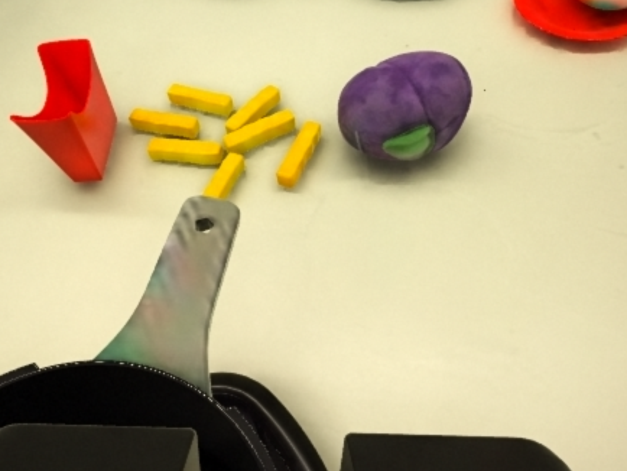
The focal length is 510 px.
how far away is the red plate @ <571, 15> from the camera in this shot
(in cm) approx. 41.2 cm
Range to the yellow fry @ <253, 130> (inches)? approx. 13.8 in
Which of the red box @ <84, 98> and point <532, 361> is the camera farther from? the red box @ <84, 98>
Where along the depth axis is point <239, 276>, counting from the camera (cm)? approx. 30.4 cm
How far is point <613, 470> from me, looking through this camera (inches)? approx. 9.6 in
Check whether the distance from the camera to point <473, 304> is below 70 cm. yes
